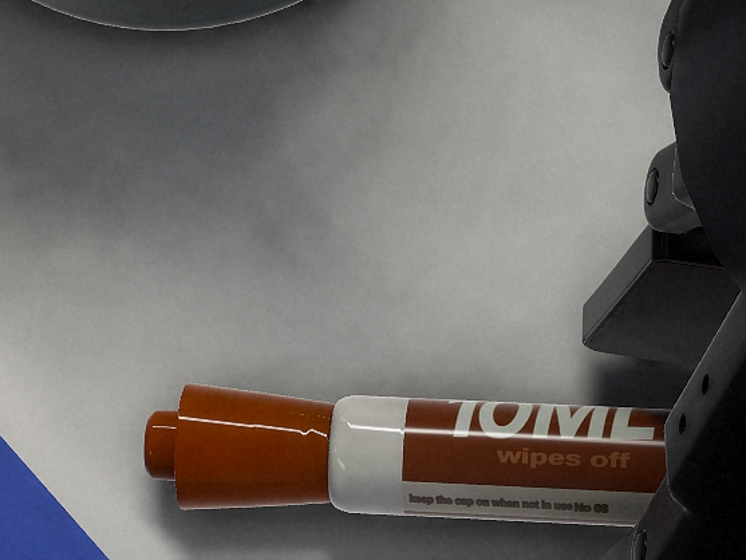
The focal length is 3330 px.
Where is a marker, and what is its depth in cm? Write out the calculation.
Position in the image: (557, 465)
Opposite edges: (496, 519), (501, 402)
Span in pixels = sqrt((501 - 496)^2 + (519 - 402)^2) = 117 px
Real span ≈ 1.7 cm
Distance = focal length * real span / span in pixels = 3330 * 1.7 / 117 = 48.4 cm
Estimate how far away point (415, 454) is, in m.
0.484
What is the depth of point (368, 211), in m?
0.520
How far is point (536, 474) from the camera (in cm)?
48.2
